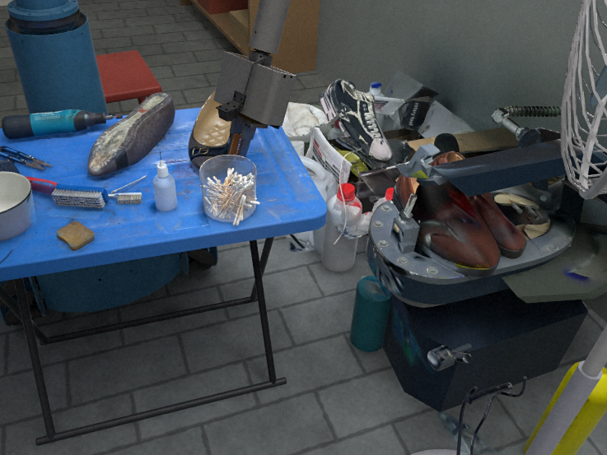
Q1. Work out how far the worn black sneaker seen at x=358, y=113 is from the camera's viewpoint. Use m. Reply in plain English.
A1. 1.52 m, roughly.

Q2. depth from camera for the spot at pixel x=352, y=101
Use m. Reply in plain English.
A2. Depth: 1.53 m.

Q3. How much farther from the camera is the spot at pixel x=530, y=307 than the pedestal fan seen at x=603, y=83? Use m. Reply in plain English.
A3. About 0.68 m.

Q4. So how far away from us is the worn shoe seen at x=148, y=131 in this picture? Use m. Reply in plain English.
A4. I'd say 1.04 m.

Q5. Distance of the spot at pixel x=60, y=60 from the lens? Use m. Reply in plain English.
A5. Roughly 1.14 m from the viewpoint.

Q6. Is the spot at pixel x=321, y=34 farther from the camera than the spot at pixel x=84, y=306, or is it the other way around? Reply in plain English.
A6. I'd go with the spot at pixel x=321, y=34.

